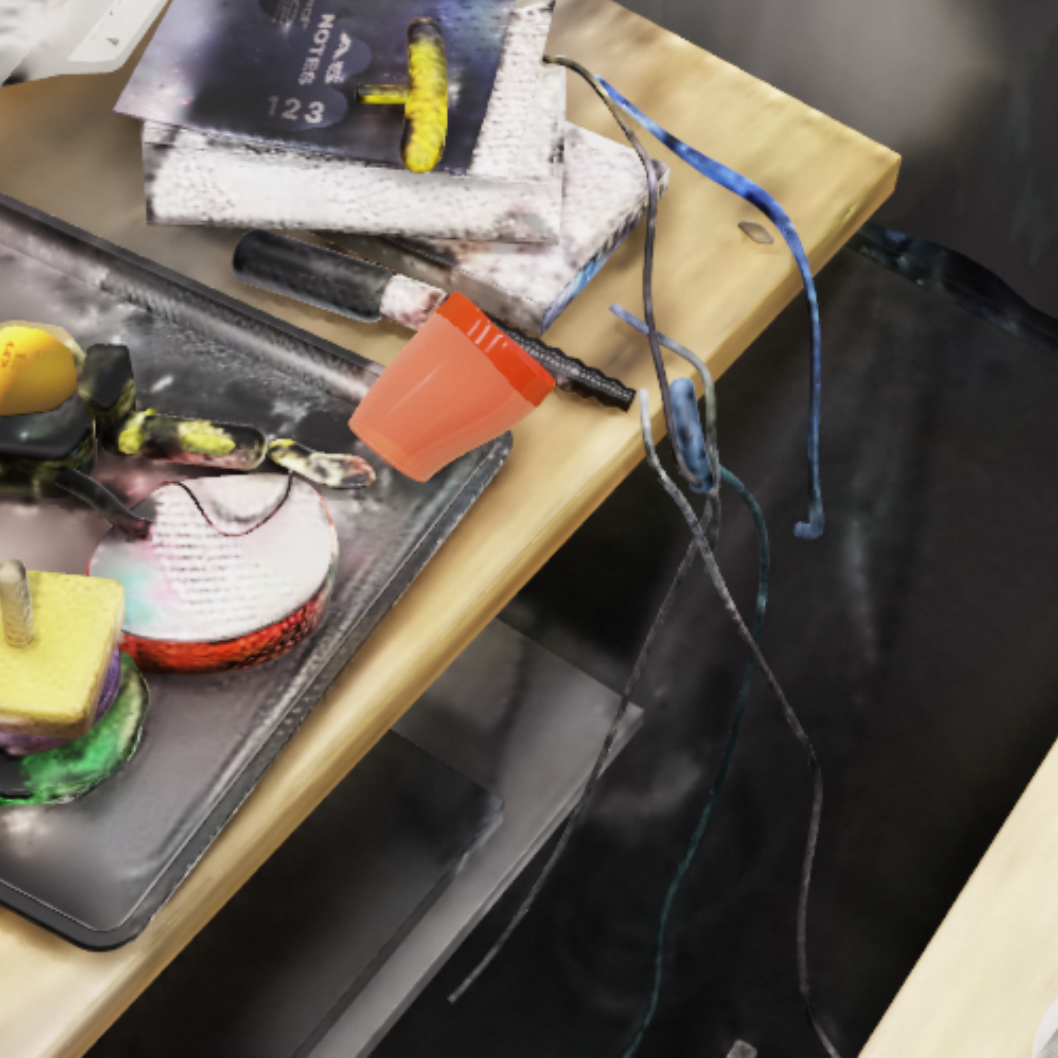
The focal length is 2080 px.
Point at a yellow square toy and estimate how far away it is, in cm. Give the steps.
Location: (39, 647)
Edges: (4, 733), (37, 570)
Size in the image = sqrt((37 - 4)^2 + (733 - 570)^2) = 166 px
Physical size ≈ 7.2 cm
Depth = focal length * physical size / size in the image = 2080 * 7.2 / 166 = 90.2 cm
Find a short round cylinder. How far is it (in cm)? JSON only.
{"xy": [263, 548], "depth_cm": 95.4}
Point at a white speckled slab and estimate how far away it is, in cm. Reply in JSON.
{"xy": [520, 107], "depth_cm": 117.7}
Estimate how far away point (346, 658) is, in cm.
93.4
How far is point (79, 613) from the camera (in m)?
0.887
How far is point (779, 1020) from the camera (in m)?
1.616
